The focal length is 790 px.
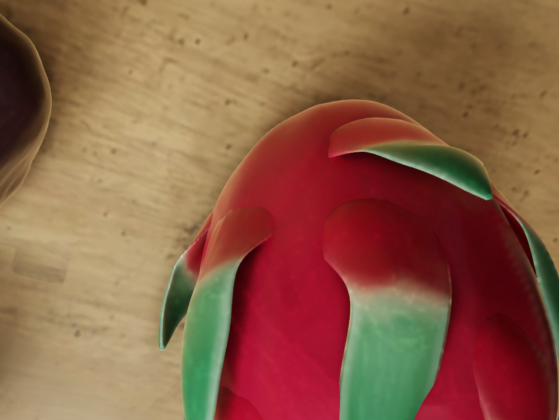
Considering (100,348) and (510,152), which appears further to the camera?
(510,152)

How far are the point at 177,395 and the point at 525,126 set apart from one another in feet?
0.479

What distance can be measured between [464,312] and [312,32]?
11.2 centimetres

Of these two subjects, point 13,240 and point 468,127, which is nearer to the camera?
point 13,240

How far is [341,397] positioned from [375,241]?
1.33 inches

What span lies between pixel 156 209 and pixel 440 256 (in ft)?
0.334

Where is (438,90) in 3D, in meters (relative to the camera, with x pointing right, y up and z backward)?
(0.052, 0.039, -0.258)

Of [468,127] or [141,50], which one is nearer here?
[141,50]

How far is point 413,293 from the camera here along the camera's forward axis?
160 millimetres

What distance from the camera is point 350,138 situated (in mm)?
190

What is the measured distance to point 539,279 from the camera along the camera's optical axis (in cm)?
18.4

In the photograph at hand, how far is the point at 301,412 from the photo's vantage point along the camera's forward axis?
0.164 metres

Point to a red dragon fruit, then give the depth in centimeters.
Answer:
[307, 305], 17.0 centimeters

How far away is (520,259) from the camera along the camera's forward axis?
0.621 feet

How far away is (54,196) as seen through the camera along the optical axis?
0.233 metres

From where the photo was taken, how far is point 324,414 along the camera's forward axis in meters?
0.162

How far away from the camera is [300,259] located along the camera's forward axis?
0.577ft

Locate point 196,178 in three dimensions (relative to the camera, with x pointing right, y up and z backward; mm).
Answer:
(-26, 10, -243)
